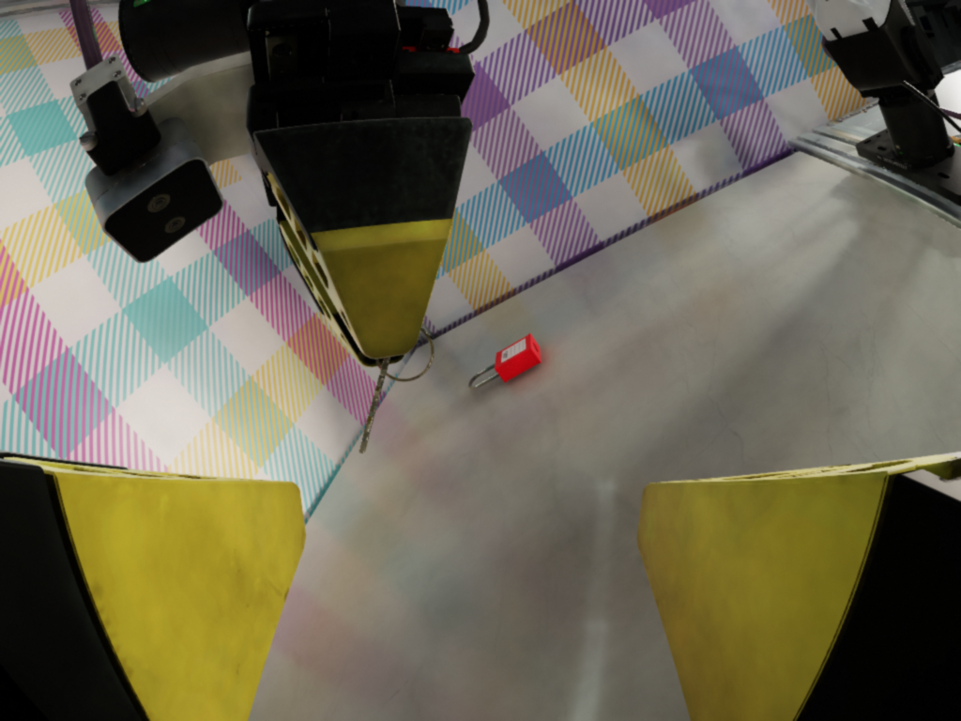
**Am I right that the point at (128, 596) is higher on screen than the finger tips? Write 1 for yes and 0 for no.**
0.

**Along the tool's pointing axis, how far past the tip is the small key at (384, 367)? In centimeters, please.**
I'd say 5.0 cm.

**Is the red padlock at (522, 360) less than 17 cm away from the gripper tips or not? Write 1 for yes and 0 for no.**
0

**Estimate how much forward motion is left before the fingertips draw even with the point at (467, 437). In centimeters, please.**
About 34.6 cm.

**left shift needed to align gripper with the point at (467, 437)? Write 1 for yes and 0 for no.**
1

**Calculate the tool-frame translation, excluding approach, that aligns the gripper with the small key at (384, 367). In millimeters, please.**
Shift 26 mm left and 22 mm up.

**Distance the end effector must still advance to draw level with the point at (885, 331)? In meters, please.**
That'd be 0.125 m.

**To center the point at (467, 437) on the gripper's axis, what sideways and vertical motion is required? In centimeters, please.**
It's 1.0 cm left and 8.8 cm down in the gripper's frame.

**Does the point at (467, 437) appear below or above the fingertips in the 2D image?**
In the 2D image, the point at (467, 437) is above the fingertips.

